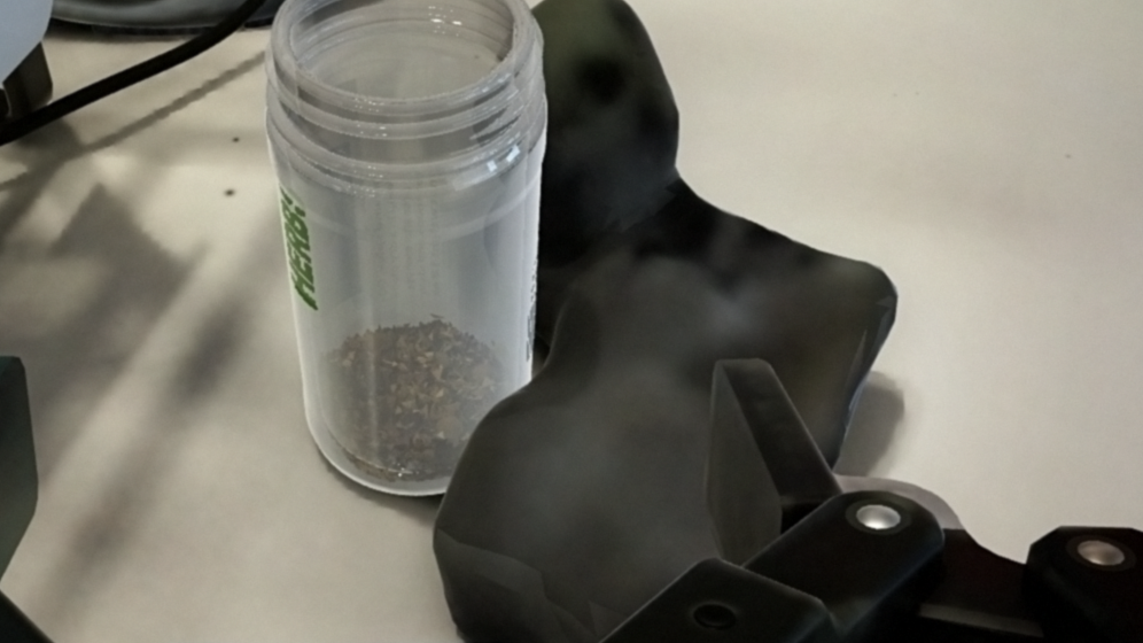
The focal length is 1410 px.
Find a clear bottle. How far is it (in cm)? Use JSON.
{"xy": [409, 248], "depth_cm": 23.2}
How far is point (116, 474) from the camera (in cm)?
29.2
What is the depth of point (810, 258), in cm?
28.2
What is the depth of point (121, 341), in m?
0.32
